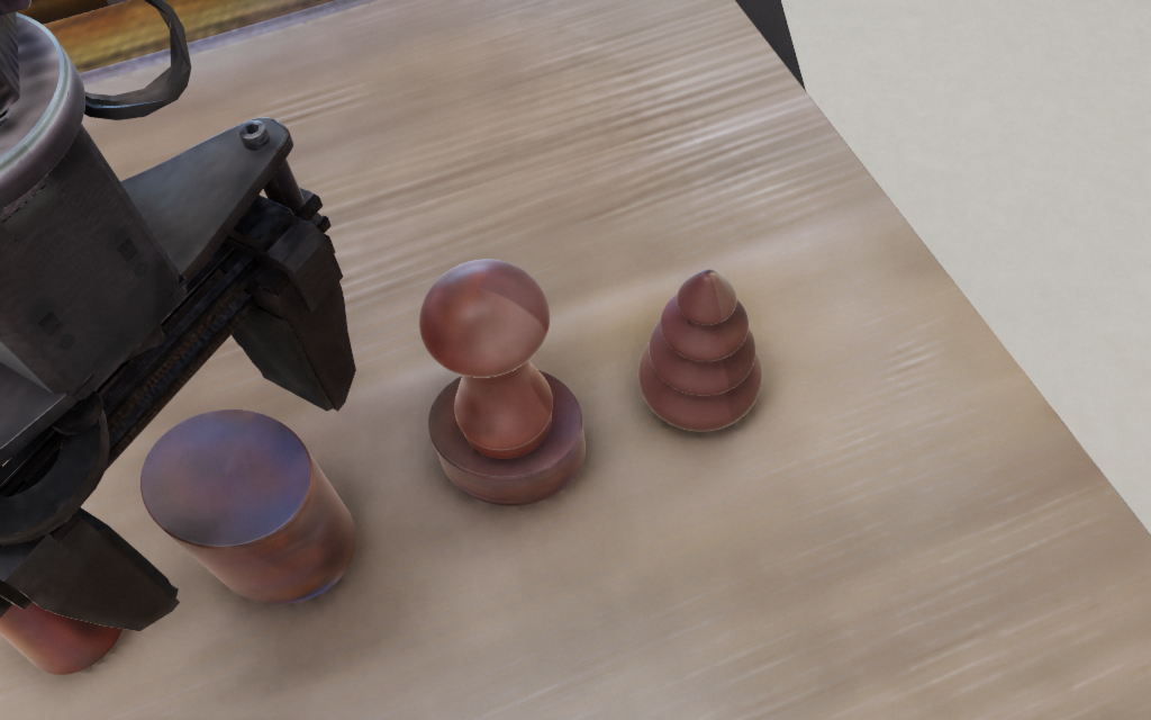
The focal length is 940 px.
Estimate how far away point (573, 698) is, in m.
0.224
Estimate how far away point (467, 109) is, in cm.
33.4
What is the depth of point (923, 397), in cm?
26.1
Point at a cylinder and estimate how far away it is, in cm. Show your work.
Pixel: (200, 466)
Edge pixels: (169, 429), (339, 578)
Size in the image = sqrt((339 - 169)^2 + (578 - 429)^2) = 226 px
True size ≈ 5.6 cm
Distance = focal length * true size / size in the image = 940 * 5.6 / 226 = 23.3 cm
